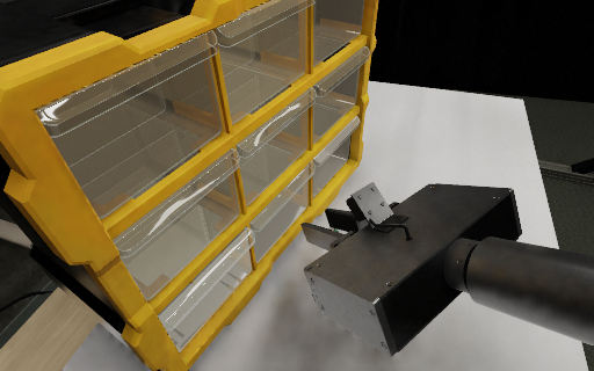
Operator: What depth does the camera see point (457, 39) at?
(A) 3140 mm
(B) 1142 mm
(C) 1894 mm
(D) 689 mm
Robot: C
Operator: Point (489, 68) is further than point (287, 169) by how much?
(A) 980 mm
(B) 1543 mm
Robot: B
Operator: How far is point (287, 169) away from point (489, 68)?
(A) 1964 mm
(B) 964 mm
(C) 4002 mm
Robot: A
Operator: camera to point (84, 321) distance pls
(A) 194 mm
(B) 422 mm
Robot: B
